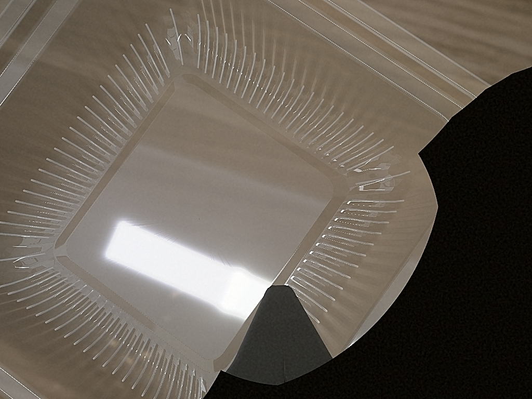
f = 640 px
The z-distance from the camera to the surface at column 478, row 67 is 19.4 centimetres.
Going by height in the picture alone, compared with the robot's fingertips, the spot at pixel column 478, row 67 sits higher.
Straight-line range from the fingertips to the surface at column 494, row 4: 12.5 centimetres.
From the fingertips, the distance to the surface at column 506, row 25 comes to 12.2 centimetres.
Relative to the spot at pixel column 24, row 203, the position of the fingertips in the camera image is lower.
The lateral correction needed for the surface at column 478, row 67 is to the right.
